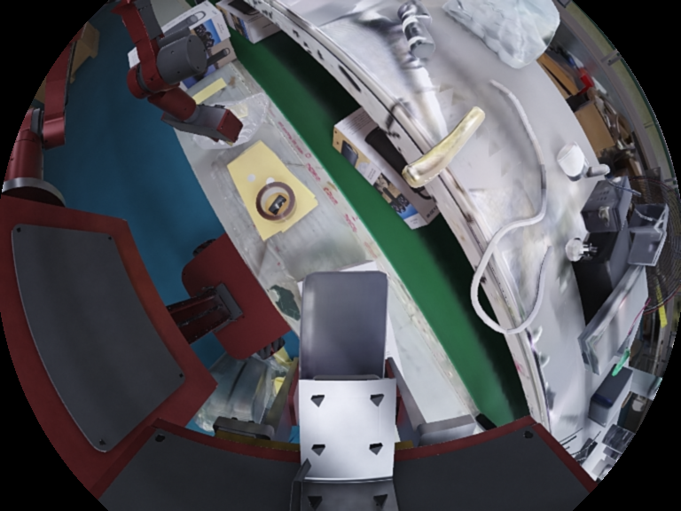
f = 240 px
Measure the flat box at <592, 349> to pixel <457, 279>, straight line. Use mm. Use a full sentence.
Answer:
The straight-line distance between the flat box at <592, 349> and pixel <457, 279> is 572 millimetres.
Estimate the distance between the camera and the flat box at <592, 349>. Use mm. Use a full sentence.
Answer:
From where the picture was taken, the flat box at <592, 349> is about 145 millimetres away.
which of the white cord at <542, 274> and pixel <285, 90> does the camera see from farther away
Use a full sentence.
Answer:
Comparing how far the white cord at <542, 274> and pixel <285, 90> are from the camera, the farther is pixel <285, 90>.
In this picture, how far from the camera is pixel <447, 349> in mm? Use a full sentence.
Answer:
The z-distance from the camera to pixel <447, 349> is 707 millimetres.
